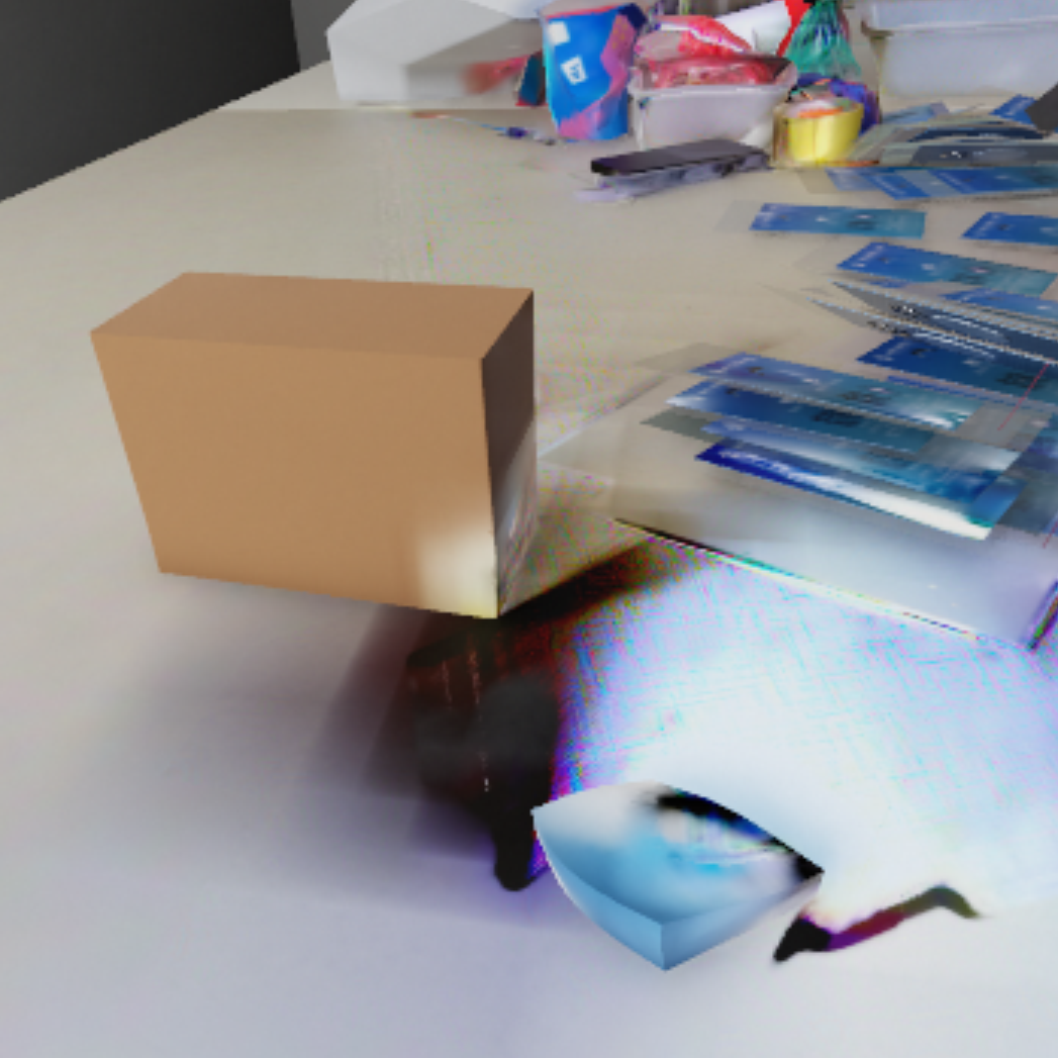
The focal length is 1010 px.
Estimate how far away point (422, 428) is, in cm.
37.7
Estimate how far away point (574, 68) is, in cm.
108.6
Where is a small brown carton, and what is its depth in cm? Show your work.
Location: (419, 459)
Endpoints: (118, 433), (535, 453)
Span in pixels = √((535 - 118)² + (453 - 433)²) = 417 px
Actual span ≈ 17.3 cm
Distance = focal length · actual span / span in pixels = 1010 · 17.3 / 417 = 41.9 cm
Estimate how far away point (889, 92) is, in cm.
124.6
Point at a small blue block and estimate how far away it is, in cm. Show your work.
Location: (629, 838)
Endpoints: (573, 903), (748, 818)
Span in pixels = √((748 - 573)² + (903 - 818)²) = 195 px
Actual span ≈ 5.7 cm
Distance = focal length · actual span / span in pixels = 1010 · 5.7 / 195 = 29.5 cm
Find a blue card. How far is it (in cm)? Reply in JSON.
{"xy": [977, 177], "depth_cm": 90.6}
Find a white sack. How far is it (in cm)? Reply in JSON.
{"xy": [486, 25], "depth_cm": 116.3}
